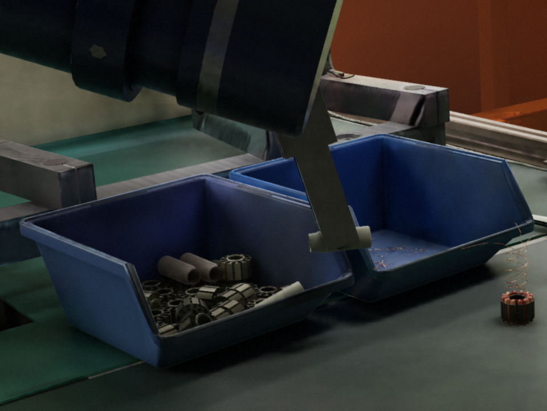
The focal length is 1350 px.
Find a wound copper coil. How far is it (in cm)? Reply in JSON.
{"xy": [510, 311], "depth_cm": 69.2}
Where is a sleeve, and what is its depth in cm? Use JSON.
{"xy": [169, 264], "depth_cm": 75.0}
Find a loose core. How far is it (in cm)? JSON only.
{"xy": [241, 268], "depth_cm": 74.4}
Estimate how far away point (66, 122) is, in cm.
112.8
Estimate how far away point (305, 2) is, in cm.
40.9
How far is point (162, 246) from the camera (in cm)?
76.8
